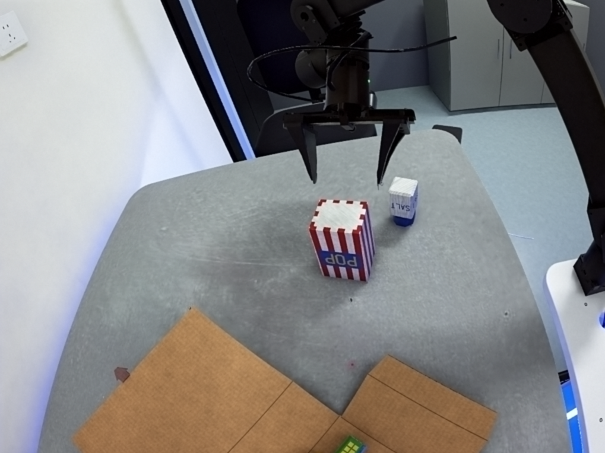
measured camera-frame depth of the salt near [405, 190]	41.5 centimetres
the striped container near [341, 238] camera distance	36.2 centimetres
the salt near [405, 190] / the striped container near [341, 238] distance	12.8 centimetres
